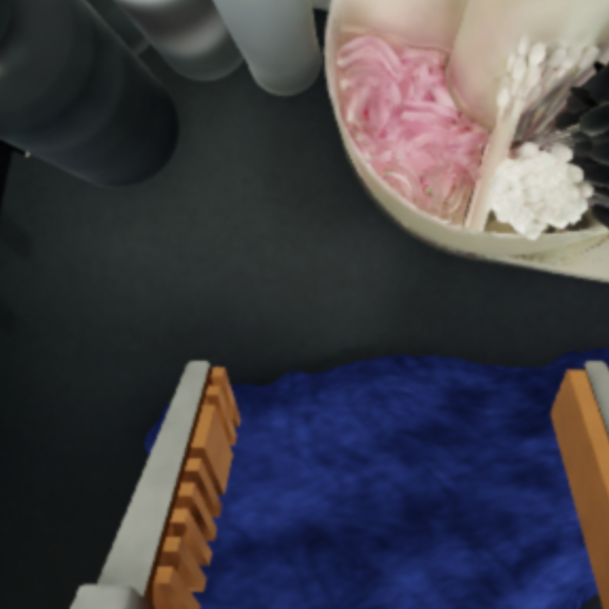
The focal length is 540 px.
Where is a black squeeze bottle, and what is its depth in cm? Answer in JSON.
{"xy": [56, 102], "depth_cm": 17.4}
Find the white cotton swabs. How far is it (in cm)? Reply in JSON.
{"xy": [542, 183], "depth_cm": 15.7}
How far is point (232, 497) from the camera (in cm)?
22.6
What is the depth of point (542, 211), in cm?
15.6
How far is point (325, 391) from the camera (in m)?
0.233
